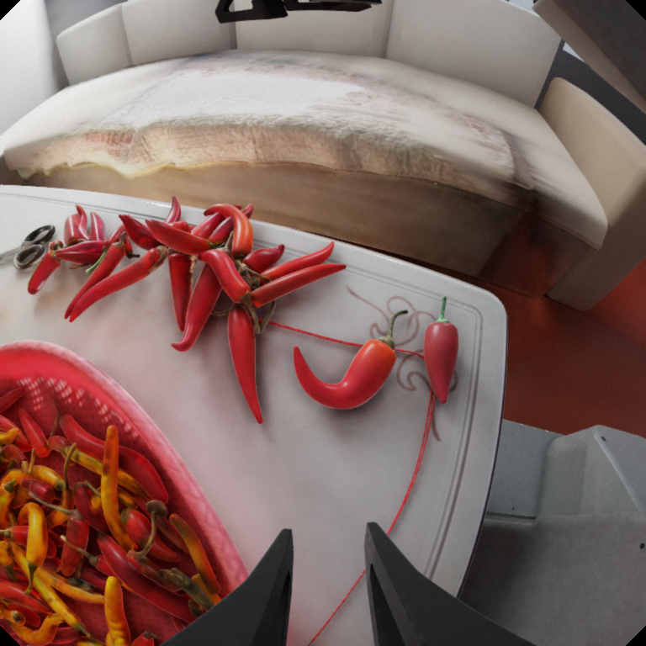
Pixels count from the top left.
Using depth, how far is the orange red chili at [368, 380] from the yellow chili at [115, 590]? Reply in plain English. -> The estimated distance from the yellow chili at [115, 590] to the orange red chili at [368, 380] is 203 millimeters.
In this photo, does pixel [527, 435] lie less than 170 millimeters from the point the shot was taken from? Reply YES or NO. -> NO
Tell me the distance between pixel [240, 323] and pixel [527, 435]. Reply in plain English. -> The estimated distance from pixel [527, 435] to pixel [240, 323] is 496 millimeters.
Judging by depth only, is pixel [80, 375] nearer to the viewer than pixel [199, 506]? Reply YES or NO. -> NO
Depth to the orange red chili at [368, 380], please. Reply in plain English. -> The camera sees the orange red chili at [368, 380] at a depth of 176 millimeters.
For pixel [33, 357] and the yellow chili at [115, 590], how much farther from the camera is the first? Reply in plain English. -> Taking the yellow chili at [115, 590] as the reference, pixel [33, 357] is farther away by 51 millimeters.
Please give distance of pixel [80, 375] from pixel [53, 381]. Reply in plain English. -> The straight-line distance between pixel [80, 375] and pixel [53, 381] is 52 millimeters.
